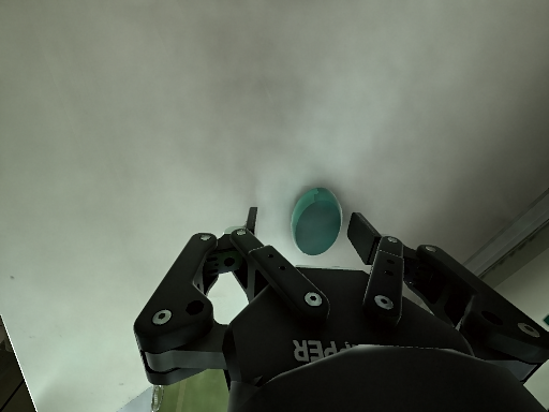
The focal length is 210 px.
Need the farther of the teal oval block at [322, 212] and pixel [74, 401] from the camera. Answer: Pixel [74, 401].
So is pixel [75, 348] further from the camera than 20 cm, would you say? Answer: Yes.
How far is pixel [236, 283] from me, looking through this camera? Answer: Approx. 22.2 cm.
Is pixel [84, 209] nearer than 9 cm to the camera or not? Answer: No.
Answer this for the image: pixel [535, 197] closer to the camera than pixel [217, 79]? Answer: No.
